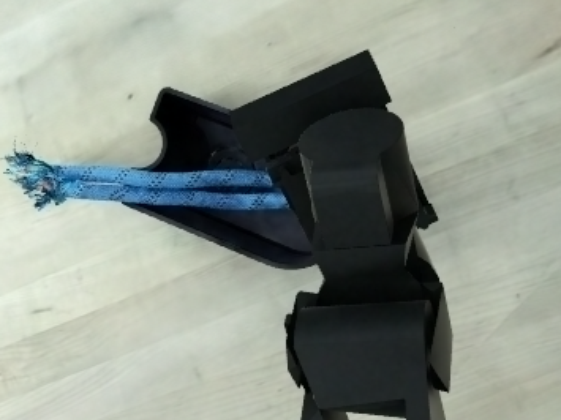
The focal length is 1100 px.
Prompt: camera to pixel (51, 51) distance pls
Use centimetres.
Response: 91.6

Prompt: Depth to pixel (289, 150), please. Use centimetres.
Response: 69.2

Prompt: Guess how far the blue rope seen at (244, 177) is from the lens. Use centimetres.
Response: 83.9

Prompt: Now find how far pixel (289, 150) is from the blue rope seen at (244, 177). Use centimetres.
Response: 15.1

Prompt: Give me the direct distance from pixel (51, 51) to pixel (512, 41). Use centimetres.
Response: 37.7

